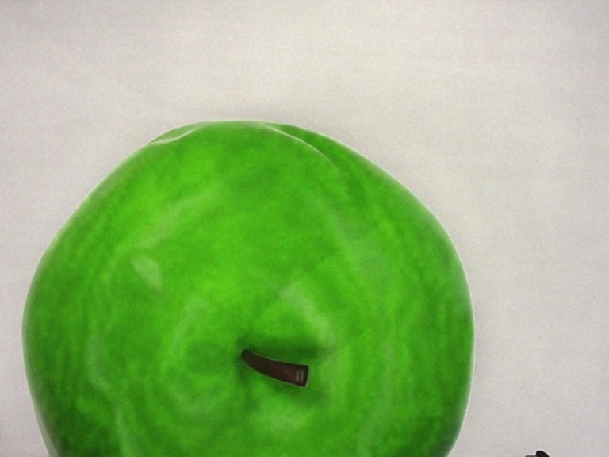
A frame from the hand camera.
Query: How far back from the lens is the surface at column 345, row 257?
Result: roughly 104 millimeters
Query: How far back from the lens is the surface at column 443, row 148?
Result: roughly 176 millimeters
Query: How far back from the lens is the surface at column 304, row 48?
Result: roughly 177 millimeters
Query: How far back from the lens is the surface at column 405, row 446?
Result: roughly 105 millimeters
